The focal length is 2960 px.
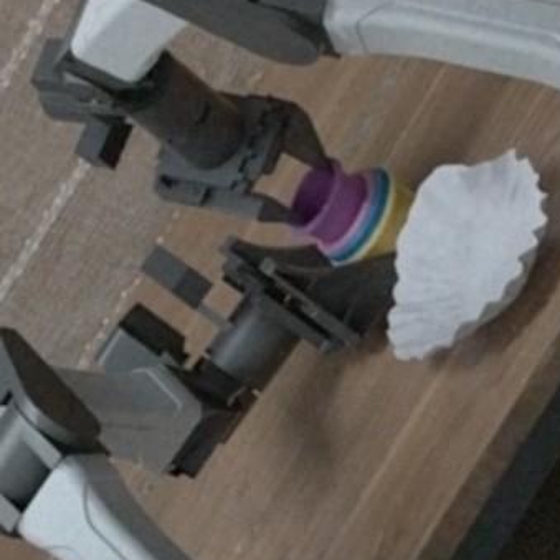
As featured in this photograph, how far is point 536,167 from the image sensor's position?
2204mm

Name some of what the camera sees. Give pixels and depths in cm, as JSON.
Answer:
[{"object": "white coffee filter", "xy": [489, 261], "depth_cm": 219.0}, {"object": "purple cup", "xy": [329, 217], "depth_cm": 227.8}]

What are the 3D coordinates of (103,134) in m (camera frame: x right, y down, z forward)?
(-0.136, -0.112, 2.270)

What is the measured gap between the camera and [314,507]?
7.435ft

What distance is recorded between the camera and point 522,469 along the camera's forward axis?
3741 millimetres

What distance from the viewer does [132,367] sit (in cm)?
227.5

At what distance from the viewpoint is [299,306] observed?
2.284m

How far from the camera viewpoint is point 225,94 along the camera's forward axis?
226.5cm

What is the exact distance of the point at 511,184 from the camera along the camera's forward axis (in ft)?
7.124

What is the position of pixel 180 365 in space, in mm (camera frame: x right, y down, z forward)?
(-76, 66, 2268)

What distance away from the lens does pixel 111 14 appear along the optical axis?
6.630 feet
